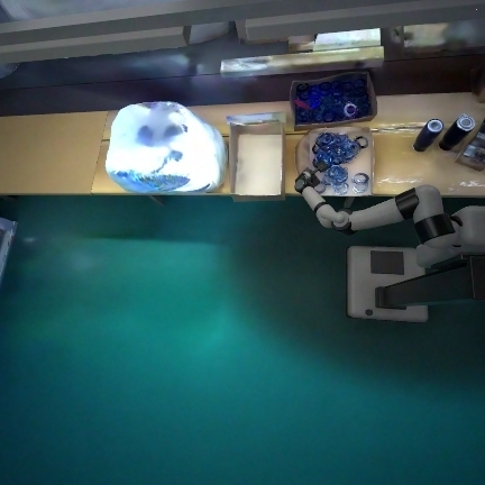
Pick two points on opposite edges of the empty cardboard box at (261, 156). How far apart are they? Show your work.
Physical size ≈ 29.6 cm
Endpoints: (229, 158), (284, 155)
Size in pixels = √((284 − 229)² + (158 − 155)²) = 55 px
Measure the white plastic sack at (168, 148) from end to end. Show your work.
Physical size ≈ 60.7 cm
Endpoints: (108, 148), (226, 148)
Size in pixels = 226 − 108 = 118 px
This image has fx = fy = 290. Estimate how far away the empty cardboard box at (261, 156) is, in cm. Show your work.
Distance from the camera = focal length × physical size ÷ size in pixels = 290 × 29.6 ÷ 55 = 156.1 cm
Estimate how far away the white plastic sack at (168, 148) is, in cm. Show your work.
Distance from the camera = focal length × physical size ÷ size in pixels = 290 × 60.7 ÷ 118 = 149.2 cm
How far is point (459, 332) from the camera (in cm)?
187.9
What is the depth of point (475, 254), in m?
0.882
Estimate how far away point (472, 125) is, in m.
1.258
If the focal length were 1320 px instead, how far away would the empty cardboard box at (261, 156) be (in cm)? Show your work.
Distance from the camera = focal length × physical size ÷ size in pixels = 1320 × 29.6 ÷ 55 = 710.4 cm
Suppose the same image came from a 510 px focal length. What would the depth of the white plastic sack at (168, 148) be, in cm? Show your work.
Distance from the camera = focal length × physical size ÷ size in pixels = 510 × 60.7 ÷ 118 = 262.3 cm
